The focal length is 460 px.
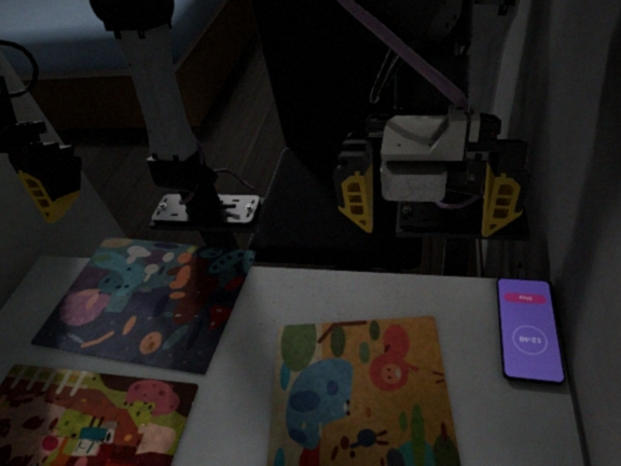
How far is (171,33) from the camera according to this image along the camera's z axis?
2.180 m

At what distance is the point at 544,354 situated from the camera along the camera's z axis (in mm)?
591

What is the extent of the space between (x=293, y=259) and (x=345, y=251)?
0.141m

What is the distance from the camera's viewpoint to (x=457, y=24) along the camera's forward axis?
320mm

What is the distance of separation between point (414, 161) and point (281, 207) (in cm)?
101.3

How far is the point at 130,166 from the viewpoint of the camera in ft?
7.701

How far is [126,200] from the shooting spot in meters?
2.169

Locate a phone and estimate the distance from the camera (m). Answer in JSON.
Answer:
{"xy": [527, 343], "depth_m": 0.605}

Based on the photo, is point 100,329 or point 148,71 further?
point 100,329

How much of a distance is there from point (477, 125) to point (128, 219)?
2.017 m

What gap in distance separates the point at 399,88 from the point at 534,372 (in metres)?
0.425

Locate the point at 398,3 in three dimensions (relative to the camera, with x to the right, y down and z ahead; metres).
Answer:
(0.050, -0.130, 0.260)

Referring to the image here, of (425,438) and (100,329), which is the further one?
(100,329)

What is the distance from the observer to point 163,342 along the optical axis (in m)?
0.709

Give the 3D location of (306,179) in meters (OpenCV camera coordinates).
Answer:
(-0.010, -0.158, 1.365)

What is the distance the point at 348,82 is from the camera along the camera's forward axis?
1272 mm

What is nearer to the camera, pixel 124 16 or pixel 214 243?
pixel 124 16

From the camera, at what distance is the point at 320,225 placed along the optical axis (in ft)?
4.029

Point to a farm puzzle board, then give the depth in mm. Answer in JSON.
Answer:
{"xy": [26, 381], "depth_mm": 702}
